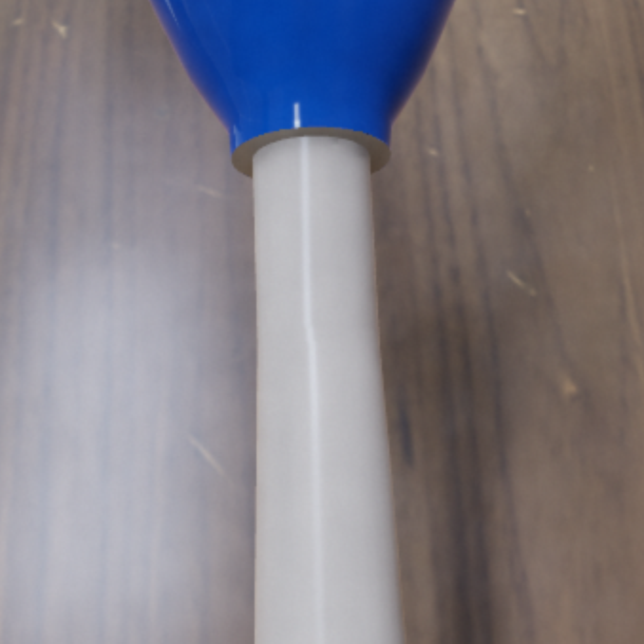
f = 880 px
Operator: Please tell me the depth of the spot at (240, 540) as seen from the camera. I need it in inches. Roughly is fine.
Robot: It's about 8 inches away.
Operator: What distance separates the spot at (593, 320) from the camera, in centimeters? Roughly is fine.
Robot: Somewhere near 22 centimeters.
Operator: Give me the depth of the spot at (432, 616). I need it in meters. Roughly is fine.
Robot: Its depth is about 0.20 meters.
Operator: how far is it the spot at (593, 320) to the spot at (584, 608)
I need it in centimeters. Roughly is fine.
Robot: 7 centimeters
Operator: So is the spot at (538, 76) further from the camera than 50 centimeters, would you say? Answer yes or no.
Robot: no
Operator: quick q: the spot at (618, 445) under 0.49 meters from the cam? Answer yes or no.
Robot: yes
